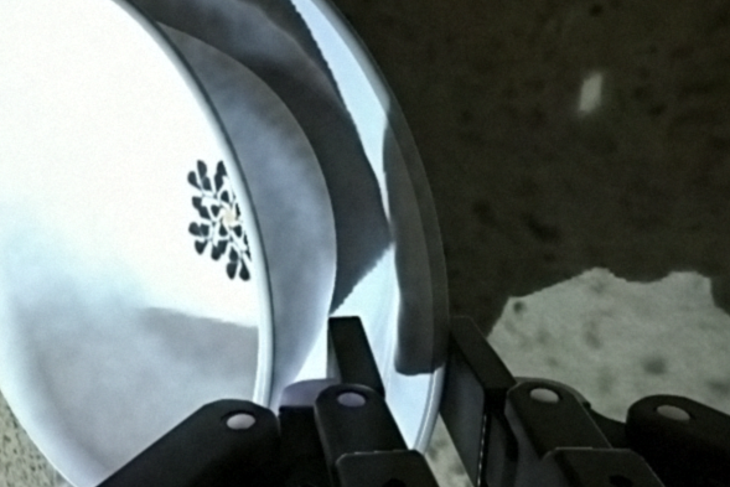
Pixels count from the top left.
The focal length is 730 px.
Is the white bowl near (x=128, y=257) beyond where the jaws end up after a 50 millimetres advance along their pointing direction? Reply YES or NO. YES
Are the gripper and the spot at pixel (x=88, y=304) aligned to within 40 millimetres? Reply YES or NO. NO
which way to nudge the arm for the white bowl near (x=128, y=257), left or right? left
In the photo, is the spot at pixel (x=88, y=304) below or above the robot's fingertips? above
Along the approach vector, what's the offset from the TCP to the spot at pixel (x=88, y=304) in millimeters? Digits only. 88
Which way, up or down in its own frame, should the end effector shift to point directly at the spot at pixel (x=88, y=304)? down
